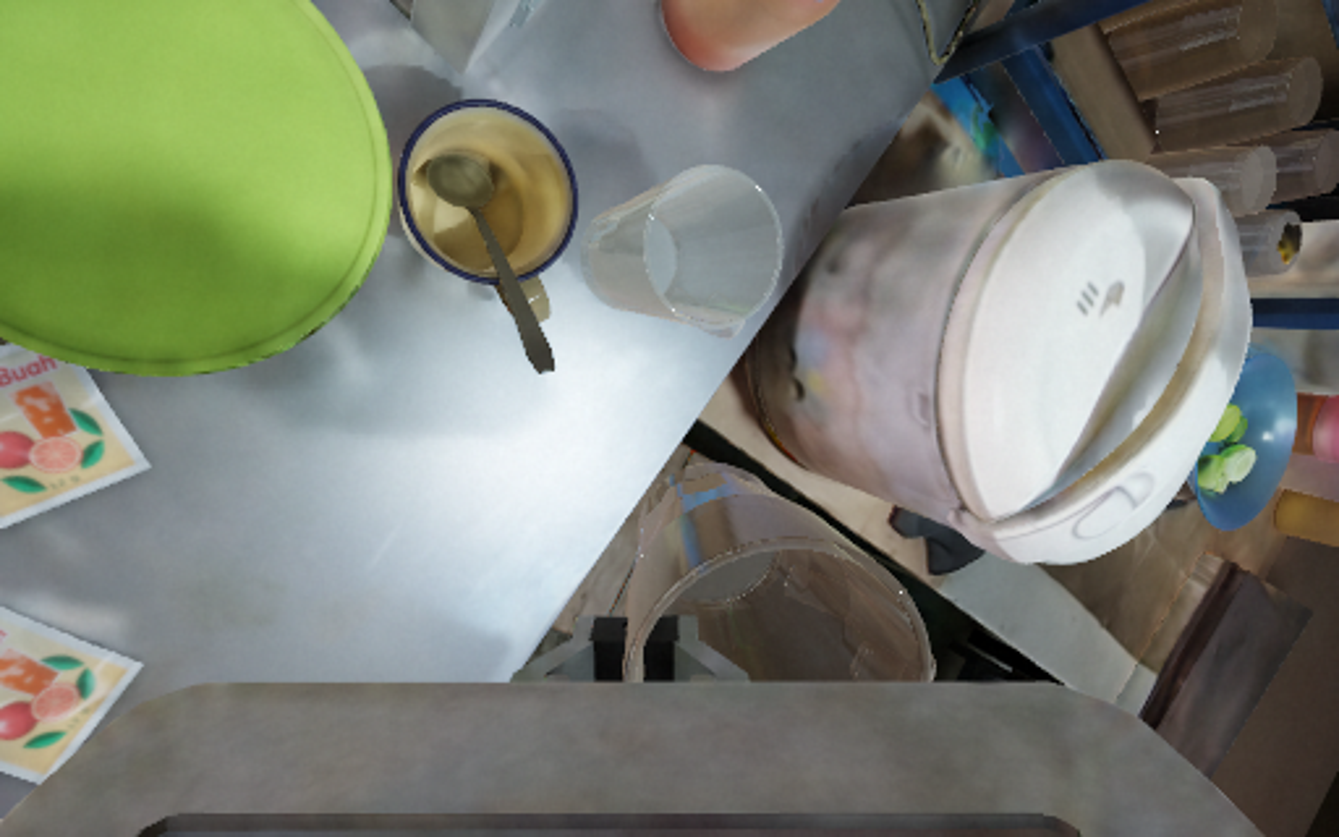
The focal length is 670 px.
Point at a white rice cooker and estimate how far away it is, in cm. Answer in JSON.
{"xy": [1084, 375], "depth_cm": 38.3}
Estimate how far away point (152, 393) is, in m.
0.337
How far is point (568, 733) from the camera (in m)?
0.125
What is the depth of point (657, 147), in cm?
42.9
